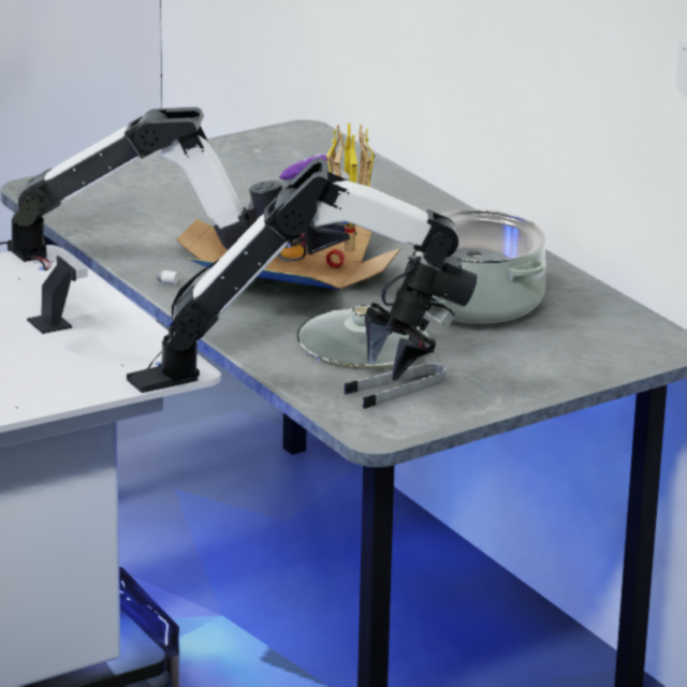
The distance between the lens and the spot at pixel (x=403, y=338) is 4.43 m.
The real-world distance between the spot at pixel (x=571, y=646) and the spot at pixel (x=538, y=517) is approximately 0.28 m.
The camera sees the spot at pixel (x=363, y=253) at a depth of 5.01 m.
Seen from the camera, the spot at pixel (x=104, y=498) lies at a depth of 4.68 m.
